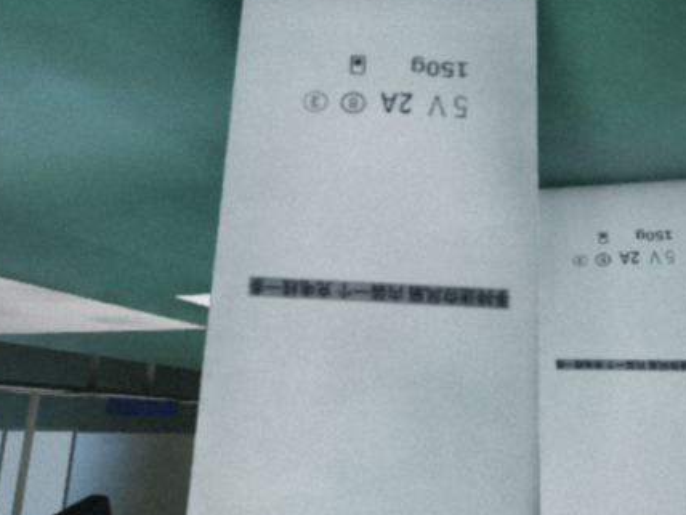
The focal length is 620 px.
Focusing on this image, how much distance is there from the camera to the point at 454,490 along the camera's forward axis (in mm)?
117

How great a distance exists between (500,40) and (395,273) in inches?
2.35

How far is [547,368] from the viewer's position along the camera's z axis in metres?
0.246

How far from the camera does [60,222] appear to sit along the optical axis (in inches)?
14.08

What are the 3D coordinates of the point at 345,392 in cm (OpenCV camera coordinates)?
(0.1, 2.7, 12.3)

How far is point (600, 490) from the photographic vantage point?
0.228 meters

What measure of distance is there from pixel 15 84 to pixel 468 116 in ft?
0.508

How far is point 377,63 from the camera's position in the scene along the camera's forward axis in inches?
5.59

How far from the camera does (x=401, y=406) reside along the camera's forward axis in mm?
122

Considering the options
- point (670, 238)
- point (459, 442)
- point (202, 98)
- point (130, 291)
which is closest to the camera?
point (459, 442)

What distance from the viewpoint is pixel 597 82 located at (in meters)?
0.186

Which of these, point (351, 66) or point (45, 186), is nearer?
point (351, 66)

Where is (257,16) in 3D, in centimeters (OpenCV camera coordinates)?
(-2.0, -5.5, 14.7)

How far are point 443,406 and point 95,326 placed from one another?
0.725 meters

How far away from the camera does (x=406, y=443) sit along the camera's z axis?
120 mm

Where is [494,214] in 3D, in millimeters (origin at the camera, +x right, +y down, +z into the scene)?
(32, -9, 131)

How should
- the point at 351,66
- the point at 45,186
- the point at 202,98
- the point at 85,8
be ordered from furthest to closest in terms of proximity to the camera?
the point at 45,186 → the point at 202,98 → the point at 85,8 → the point at 351,66

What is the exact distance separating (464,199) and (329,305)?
3.7 centimetres

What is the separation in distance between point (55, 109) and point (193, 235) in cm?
14.8

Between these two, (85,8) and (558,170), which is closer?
(85,8)

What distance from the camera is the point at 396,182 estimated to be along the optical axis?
134mm

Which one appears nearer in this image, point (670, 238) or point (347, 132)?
point (347, 132)

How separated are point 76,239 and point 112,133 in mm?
174
